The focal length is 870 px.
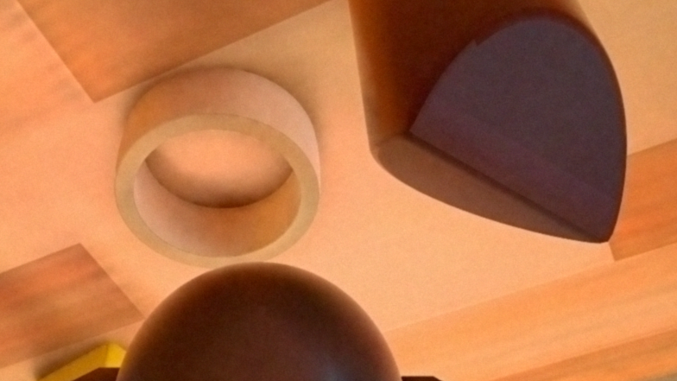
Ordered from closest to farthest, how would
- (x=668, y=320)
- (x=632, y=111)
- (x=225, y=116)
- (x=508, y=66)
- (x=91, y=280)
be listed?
(x=508, y=66) < (x=225, y=116) < (x=632, y=111) < (x=91, y=280) < (x=668, y=320)

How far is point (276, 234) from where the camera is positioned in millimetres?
175

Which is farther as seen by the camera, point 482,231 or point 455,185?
point 482,231

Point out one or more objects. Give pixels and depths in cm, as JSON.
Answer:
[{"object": "light wooden ring", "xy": [268, 108], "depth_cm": 15.9}]

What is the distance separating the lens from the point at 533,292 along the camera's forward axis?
212 millimetres

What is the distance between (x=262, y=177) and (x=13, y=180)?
53 mm

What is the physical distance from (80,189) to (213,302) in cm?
9.4

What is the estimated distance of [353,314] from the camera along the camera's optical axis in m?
0.105

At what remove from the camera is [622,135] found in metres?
0.095

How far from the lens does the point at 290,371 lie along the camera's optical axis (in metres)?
0.095

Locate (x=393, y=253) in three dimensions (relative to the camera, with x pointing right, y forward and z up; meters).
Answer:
(0.012, 0.201, -0.015)

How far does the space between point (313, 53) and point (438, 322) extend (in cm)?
8.4

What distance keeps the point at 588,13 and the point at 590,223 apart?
0.081 meters

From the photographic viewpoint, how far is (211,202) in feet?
0.615

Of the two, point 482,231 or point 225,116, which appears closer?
point 225,116

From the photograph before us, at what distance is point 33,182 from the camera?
0.593ft

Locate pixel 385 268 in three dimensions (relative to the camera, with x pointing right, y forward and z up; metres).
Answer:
(0.011, 0.204, -0.018)

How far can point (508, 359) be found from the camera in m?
0.228
